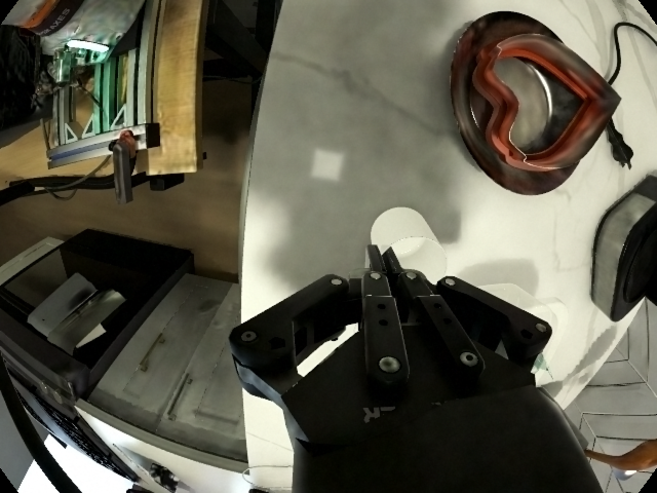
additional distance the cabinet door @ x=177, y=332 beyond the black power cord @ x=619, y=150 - 0.663 m
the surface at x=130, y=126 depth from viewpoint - 0.302 m
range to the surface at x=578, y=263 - 0.211 m
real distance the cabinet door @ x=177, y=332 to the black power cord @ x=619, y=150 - 1.116 m
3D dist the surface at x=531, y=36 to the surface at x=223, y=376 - 0.902 m
